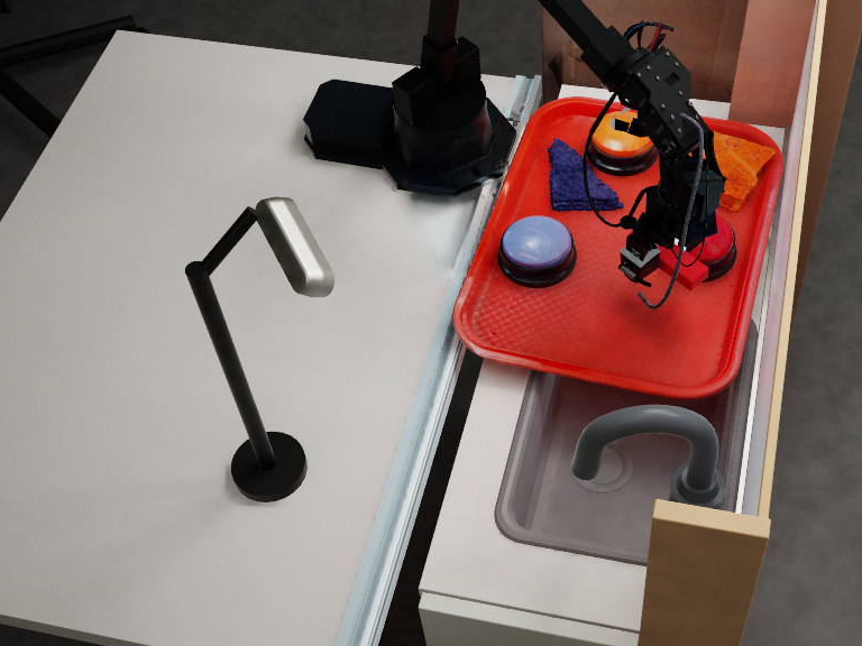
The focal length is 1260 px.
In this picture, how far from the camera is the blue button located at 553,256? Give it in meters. 1.27m
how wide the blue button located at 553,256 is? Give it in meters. 0.08m
